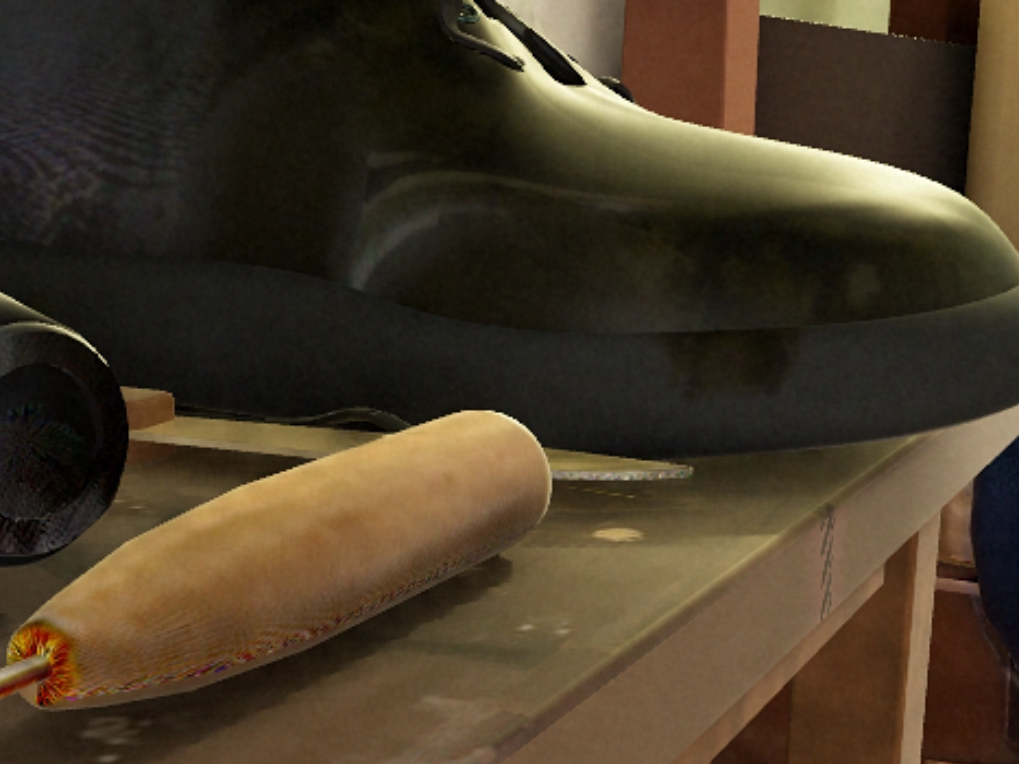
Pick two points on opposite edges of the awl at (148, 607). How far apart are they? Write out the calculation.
True size ~ 1.6 cm
Endpoints: (126, 544), (179, 691)
Size in pixels = sqrt((179 - 126)**2 + (691 - 544)**2) = 156 px
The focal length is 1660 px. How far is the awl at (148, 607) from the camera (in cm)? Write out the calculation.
Depth = focal length * true size / size in pixels = 1660 * 1.6 / 156 = 17.0 cm
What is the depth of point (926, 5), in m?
1.636
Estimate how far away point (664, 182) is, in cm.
29.0
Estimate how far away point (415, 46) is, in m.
0.317
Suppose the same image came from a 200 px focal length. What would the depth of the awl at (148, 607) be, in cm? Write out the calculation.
Depth = focal length * true size / size in pixels = 200 * 1.6 / 156 = 2.1 cm
